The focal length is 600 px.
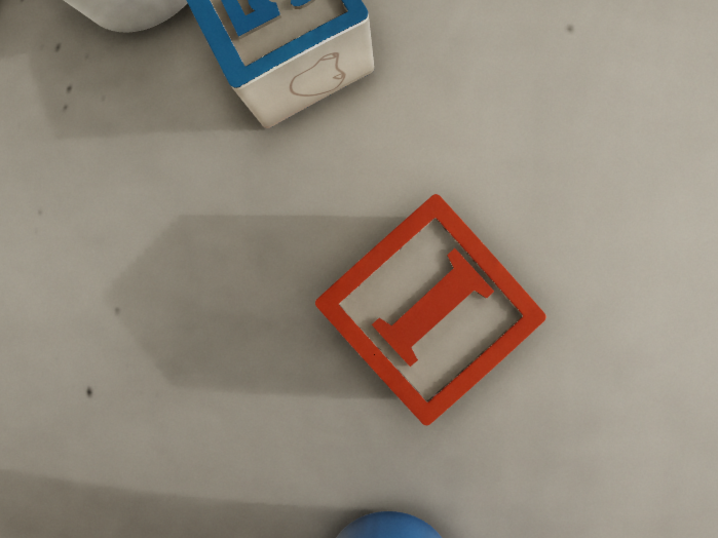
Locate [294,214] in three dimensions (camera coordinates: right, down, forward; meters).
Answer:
(-0.015, -0.012, 0.136)

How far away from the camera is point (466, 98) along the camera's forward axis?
135 millimetres

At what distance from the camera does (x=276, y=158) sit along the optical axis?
0.14 meters

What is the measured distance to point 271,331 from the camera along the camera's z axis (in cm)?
13.6

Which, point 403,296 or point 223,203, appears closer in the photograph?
point 403,296

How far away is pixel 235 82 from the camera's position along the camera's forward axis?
0.11 m

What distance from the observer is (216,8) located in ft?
0.36

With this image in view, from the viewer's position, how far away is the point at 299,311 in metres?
0.14

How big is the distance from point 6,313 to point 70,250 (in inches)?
1.04

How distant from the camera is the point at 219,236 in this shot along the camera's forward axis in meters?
0.14

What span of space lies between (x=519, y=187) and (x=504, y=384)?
0.147 feet

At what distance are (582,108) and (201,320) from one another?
0.10 meters

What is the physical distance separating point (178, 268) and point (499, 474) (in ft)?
0.29

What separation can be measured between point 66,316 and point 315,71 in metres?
0.09

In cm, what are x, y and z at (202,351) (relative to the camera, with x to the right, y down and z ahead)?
(-3.6, 1.9, 13.7)

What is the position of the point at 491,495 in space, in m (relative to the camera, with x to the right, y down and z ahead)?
(0.030, 0.052, 0.130)

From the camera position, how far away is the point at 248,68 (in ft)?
0.35

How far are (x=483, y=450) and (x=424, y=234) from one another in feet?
0.18

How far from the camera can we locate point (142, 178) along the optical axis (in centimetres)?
14.0
